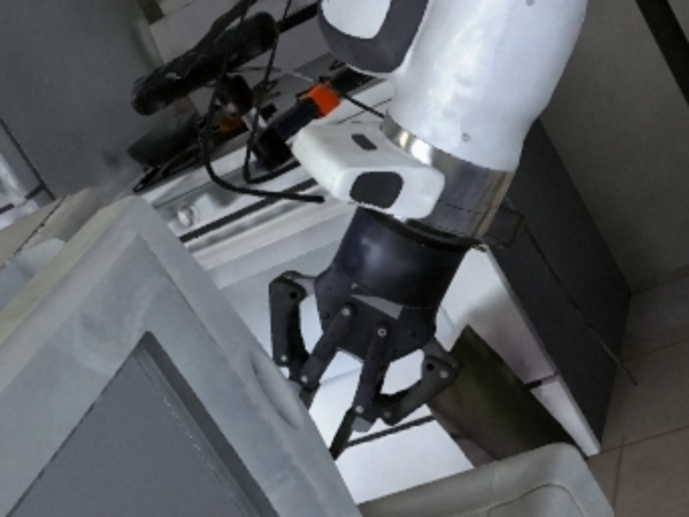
Between the spot at pixel column 41, row 435 and the spot at pixel column 514, row 406, which is at greater depth? Answer: spot at pixel column 514, row 406
please estimate depth for the spot at pixel column 510, row 303
I need it in metres. Just the number. Answer: 2.51
Of the two, the spot at pixel column 508, row 257 and the spot at pixel column 455, row 213, which one is farther back? Answer: spot at pixel column 508, row 257
quick q: the spot at pixel column 364, row 370 farther from cam than the spot at pixel column 538, row 219? Answer yes or no. Answer: No
Distance between the spot at pixel column 41, row 435 and the spot at pixel column 508, row 257 please
I need it in metres. Just the number. Answer: 2.03
